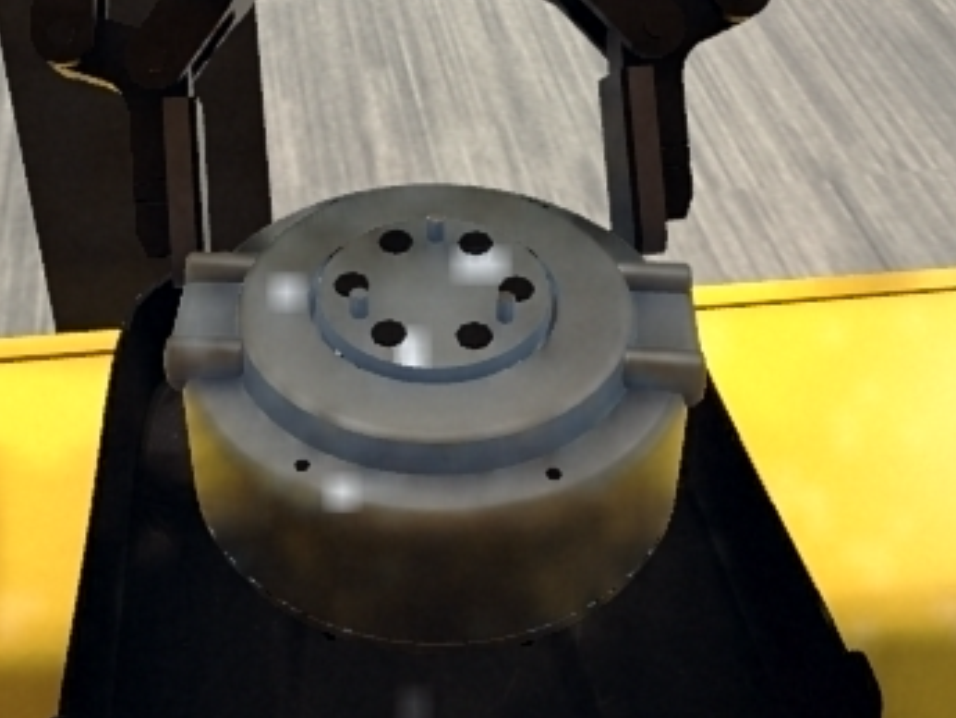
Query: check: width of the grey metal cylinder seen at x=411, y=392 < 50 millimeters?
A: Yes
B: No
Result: B: No
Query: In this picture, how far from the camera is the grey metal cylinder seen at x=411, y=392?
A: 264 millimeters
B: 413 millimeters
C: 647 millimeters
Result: A: 264 millimeters
